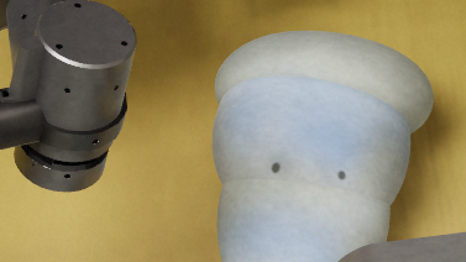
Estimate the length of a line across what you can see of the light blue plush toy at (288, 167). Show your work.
Physical size ≈ 12.2 cm
Edges: (212, 142), (391, 203)
Size in pixels = √((391 − 212)² + (203 − 142)²) = 189 px
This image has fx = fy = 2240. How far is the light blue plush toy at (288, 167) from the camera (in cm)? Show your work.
Depth = focal length × physical size / size in pixels = 2240 × 12.2 / 189 = 144.6 cm
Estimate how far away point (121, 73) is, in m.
1.18
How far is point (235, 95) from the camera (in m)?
1.43
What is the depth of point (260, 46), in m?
1.42
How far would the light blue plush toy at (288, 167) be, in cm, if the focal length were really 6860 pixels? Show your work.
Depth = focal length × physical size / size in pixels = 6860 × 12.2 / 189 = 442.8 cm
